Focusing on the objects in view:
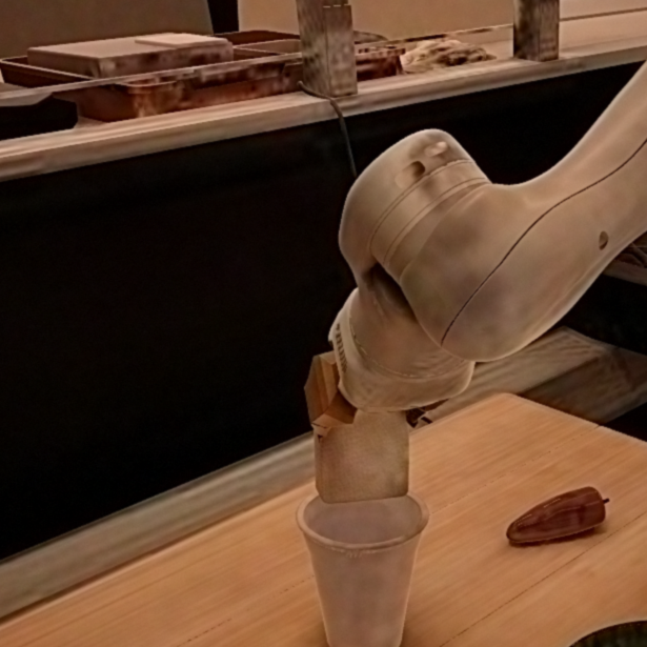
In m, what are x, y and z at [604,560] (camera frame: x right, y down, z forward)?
(0.263, 0.222, 1.040)

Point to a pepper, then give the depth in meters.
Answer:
(567, 517), 1.068 meters

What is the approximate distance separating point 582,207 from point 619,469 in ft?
2.29

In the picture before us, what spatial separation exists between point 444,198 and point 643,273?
1121 mm

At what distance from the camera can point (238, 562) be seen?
3.460 feet

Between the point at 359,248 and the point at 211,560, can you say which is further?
the point at 211,560

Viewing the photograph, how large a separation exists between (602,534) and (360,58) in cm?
68.9

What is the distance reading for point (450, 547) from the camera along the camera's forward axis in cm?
106.8

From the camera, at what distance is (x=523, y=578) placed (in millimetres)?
1016

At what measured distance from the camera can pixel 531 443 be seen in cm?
127.1

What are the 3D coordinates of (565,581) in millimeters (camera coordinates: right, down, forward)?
(220, 234, 1009)

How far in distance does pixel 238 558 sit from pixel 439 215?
22.93 inches

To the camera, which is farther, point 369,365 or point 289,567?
point 289,567

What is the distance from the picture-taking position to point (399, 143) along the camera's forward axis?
587 millimetres

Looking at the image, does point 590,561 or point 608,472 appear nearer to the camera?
point 590,561

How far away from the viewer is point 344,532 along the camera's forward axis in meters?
0.94

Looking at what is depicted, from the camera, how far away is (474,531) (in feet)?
3.59

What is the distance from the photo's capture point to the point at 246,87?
132.3 cm
